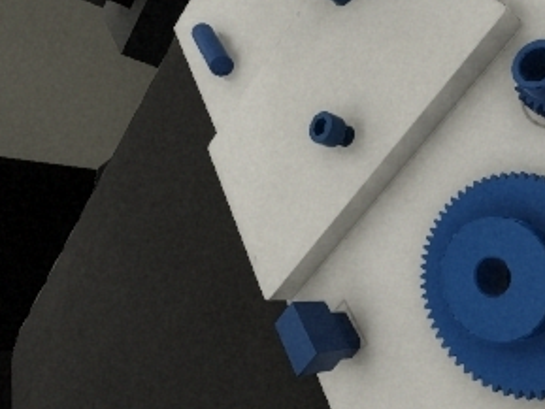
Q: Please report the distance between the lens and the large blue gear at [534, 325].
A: 101 mm.
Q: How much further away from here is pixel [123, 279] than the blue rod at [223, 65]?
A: 88 mm.
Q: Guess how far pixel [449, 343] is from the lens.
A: 131 mm.
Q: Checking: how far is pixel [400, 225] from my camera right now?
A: 164 mm.
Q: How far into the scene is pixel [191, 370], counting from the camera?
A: 276 mm.
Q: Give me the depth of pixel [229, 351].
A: 251 mm.
